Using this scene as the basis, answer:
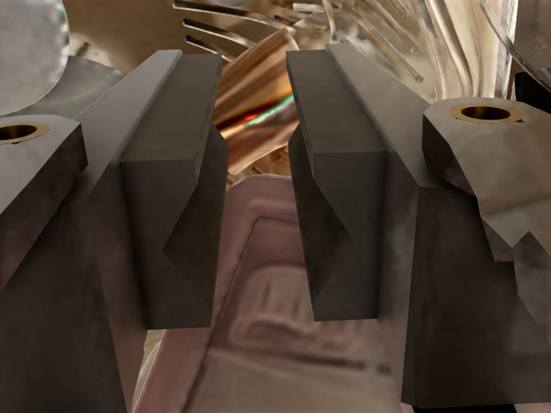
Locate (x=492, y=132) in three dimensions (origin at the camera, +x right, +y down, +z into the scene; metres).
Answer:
(0.017, -0.006, 0.044)

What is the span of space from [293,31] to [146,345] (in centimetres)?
11.5

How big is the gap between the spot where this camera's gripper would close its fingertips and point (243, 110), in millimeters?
47

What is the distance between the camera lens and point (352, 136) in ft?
0.203

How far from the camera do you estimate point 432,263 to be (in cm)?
4.9

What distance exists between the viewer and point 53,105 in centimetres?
15.2

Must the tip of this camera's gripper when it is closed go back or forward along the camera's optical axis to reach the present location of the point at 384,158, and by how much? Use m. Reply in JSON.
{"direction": "back", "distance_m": 0.052}

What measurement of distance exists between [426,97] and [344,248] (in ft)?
0.471

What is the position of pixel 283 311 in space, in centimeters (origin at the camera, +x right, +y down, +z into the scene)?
(0.2, 2.1, 11.3)

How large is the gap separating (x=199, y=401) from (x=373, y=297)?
0.056 m

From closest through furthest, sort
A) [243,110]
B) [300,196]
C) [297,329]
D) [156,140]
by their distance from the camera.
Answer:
1. [156,140]
2. [300,196]
3. [297,329]
4. [243,110]

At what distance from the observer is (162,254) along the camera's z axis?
0.203 ft

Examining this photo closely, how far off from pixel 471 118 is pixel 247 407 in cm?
7.6

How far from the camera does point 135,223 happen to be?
6.0 cm

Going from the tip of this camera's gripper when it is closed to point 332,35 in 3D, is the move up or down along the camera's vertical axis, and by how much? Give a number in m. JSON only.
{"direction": "up", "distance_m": 0.036}

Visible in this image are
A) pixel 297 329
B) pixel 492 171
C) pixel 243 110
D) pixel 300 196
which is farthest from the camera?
pixel 243 110

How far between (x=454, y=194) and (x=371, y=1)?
128 millimetres

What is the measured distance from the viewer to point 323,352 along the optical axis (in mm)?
106

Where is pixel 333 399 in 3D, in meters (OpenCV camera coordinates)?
(0.010, 0.034, 0.101)

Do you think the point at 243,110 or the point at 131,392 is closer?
the point at 131,392

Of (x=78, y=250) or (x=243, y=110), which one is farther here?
(x=243, y=110)

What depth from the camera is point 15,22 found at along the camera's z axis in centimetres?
11.2

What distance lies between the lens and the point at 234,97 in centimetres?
15.5

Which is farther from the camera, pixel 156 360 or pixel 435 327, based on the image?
pixel 156 360

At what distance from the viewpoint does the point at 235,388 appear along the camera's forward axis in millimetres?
107

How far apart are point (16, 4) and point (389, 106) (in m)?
0.081

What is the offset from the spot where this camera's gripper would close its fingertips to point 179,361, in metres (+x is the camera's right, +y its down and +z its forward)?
(-0.015, 0.049, 0.002)
